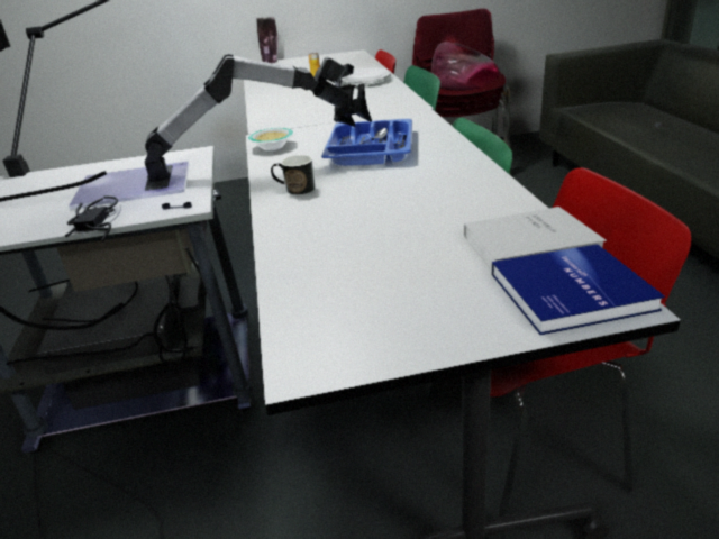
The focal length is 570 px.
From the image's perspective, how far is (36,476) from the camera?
1.790 metres

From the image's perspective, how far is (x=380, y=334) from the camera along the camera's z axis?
3.474 ft

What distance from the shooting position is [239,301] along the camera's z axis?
2.313 m

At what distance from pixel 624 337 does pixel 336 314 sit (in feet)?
1.736

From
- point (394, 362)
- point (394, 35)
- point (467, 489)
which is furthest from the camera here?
point (394, 35)

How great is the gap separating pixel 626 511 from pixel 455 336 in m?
0.886

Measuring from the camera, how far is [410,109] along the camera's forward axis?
7.573 feet

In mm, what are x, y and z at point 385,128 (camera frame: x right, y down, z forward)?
(93, -499, 2009)

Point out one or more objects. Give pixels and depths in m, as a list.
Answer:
- green-rimmed bowl [267, 146]: 1.990 m
- blue book [595, 276]: 1.099 m
- black mug [300, 173]: 1.621 m
- white book [531, 237]: 1.247 m
- white plates [376, 75]: 2.785 m
- dark red container [267, 38]: 3.341 m

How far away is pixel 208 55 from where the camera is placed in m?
3.426

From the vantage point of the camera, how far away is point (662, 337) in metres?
2.087

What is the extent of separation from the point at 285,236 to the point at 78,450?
109.4 centimetres

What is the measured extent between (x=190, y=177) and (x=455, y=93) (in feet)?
6.163

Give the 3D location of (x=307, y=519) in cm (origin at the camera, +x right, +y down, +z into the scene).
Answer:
(-14.5, 69.3, 157.5)

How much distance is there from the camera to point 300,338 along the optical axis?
3.507 feet

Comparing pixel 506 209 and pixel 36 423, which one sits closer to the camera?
pixel 506 209

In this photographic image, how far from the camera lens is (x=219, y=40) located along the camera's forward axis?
3.399 meters

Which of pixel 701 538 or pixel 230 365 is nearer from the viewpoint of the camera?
pixel 701 538
